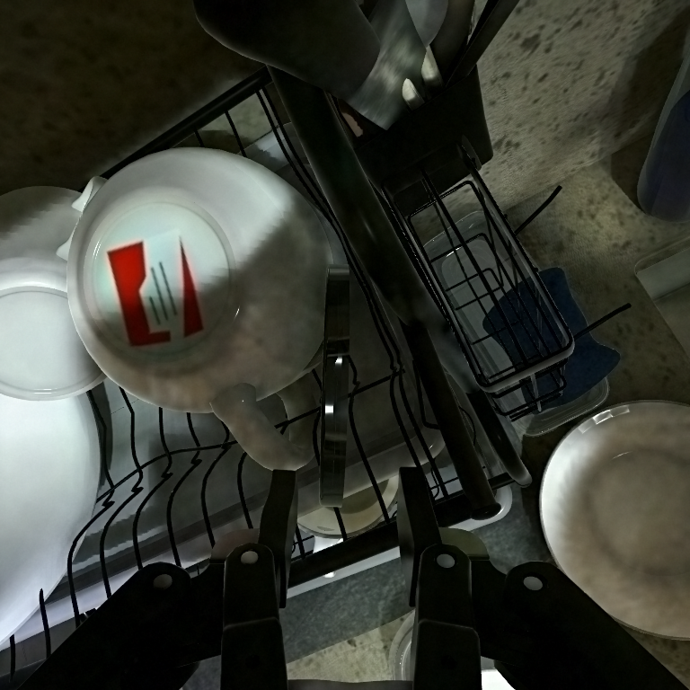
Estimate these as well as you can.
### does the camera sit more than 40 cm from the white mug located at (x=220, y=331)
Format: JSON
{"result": false}

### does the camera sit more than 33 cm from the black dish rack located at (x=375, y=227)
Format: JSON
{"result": false}

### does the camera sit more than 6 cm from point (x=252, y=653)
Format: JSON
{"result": true}

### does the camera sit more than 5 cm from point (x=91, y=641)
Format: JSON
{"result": true}

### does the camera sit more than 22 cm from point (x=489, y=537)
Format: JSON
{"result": true}

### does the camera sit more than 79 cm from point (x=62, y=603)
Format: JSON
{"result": false}

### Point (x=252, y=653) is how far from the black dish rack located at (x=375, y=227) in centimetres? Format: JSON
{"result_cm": 12.8}

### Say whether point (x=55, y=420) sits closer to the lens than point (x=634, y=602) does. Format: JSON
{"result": true}

